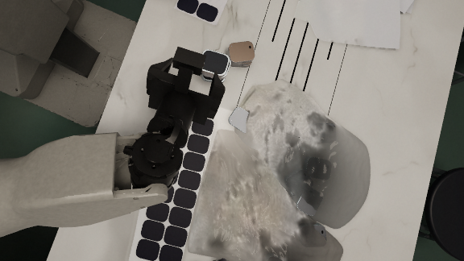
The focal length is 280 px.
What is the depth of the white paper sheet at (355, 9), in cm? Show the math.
Actual size ≈ 24.5 cm
Edges: (297, 5), (400, 13)
Size in pixels = √((400 − 297)² + (13 − 5)²) = 103 px
Depth = focal length × actual size ÷ size in pixels = 280 × 24.5 ÷ 103 = 66.6 cm
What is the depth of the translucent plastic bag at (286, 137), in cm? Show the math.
Actual size ≈ 37.0 cm
Edges: (243, 99), (363, 204)
Size in pixels = √((363 − 243)² + (204 − 99)²) = 159 px
Depth = focal length × actual size ÷ size in pixels = 280 × 37.0 ÷ 159 = 65.2 cm
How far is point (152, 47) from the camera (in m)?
0.692
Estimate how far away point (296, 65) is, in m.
0.697
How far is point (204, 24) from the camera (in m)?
0.702
